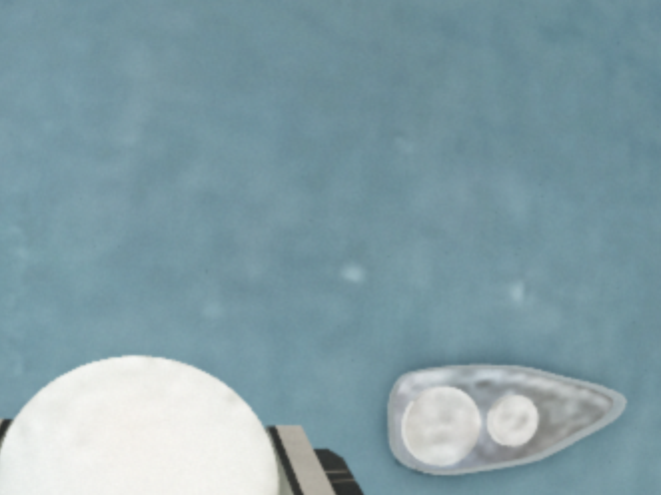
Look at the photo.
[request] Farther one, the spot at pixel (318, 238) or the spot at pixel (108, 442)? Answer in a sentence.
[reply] That would be the spot at pixel (318, 238).
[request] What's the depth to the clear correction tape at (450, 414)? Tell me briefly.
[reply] 10 inches from the camera.
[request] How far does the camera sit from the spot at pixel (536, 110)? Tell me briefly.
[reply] 11 inches from the camera.
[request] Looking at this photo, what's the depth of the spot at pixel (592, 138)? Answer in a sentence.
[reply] The depth is 11 inches.
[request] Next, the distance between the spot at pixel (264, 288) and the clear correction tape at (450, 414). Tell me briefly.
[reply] Just about 3 inches.
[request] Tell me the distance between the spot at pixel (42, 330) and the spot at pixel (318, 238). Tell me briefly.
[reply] Best guess: 4 inches.
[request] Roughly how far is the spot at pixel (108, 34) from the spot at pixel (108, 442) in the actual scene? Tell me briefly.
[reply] Looks like 7 inches.
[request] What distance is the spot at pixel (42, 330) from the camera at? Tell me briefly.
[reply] 9 inches or so.
